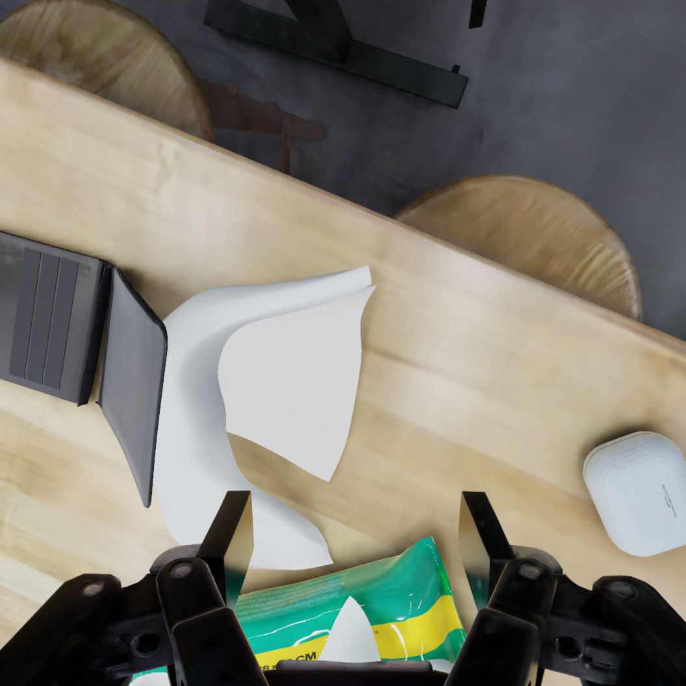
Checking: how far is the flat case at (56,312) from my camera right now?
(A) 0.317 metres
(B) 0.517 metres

(A)

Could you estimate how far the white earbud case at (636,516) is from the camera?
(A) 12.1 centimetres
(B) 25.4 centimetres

(B)

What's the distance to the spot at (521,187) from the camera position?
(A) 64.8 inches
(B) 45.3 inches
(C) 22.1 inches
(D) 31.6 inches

(C)

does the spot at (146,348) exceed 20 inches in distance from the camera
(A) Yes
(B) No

(B)

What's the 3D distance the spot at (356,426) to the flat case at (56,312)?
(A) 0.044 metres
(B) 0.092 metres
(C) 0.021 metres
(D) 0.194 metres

(D)

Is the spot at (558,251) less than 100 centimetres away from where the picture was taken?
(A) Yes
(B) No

(A)

